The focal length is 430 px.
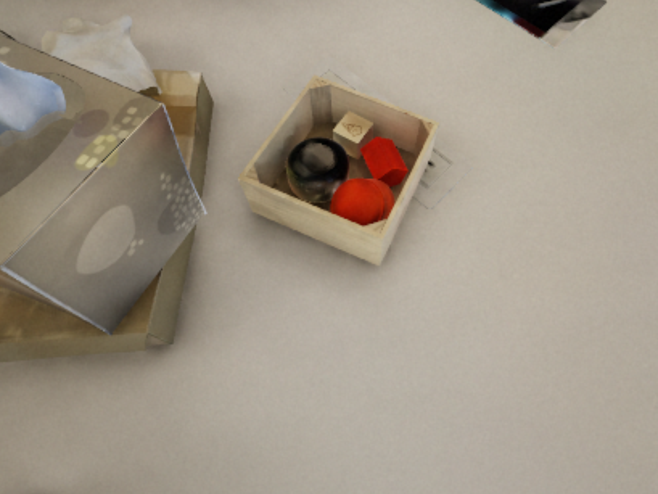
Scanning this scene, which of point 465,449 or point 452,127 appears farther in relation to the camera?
point 452,127

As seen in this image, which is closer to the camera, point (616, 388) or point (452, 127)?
point (616, 388)

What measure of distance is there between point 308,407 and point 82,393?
167 millimetres

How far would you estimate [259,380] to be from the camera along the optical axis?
0.37 metres

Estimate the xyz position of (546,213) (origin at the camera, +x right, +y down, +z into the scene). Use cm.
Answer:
(22.3, -3.6, 40.6)

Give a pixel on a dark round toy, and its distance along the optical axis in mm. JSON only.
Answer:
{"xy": [312, 166], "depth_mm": 390}

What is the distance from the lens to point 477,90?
469 mm

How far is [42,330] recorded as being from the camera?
338mm

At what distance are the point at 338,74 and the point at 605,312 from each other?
1.223 ft

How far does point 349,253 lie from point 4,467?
0.28 metres

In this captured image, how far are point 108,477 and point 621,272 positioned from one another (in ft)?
1.46

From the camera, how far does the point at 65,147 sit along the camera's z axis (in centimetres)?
24.6

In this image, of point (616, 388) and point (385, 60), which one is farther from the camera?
point (385, 60)

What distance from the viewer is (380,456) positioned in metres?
0.35

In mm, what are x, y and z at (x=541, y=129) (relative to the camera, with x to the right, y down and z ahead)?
(244, -135, 443)

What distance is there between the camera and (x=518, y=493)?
12.90 inches

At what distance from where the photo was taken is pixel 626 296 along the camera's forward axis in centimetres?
37.0

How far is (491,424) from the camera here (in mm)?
345
